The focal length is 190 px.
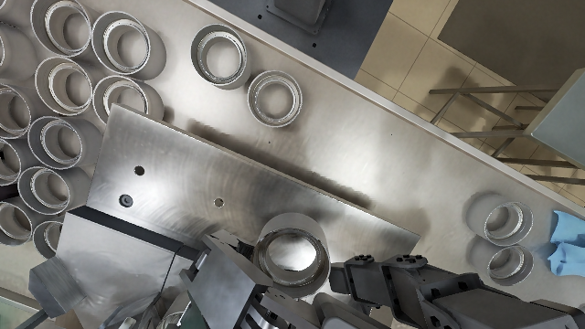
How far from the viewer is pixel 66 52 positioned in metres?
0.246

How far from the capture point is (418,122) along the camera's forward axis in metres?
0.272

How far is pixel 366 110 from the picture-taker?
28.0cm

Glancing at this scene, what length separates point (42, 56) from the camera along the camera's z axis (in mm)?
265

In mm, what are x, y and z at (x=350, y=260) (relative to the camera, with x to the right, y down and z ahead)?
(49, 82, 165)

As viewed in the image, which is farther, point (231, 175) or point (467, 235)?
point (467, 235)

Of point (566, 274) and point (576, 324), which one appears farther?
point (566, 274)

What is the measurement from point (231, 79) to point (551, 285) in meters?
0.629

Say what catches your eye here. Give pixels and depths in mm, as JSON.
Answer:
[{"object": "silver metal ring", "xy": [304, 285], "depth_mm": 184}, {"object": "stool", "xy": [568, 134], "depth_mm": 576}]

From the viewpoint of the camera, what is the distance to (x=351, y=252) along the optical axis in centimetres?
23.0

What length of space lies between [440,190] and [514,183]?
11.5 cm

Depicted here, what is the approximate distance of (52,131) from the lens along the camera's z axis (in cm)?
26.8

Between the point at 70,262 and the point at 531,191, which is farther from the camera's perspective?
the point at 531,191

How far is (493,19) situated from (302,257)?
1.473m

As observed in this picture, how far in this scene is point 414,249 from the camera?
1.063ft

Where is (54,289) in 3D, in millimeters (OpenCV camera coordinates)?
(-244, 128, 198)

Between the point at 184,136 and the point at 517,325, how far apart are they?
24.9 centimetres

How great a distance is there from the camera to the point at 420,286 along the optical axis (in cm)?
10.2
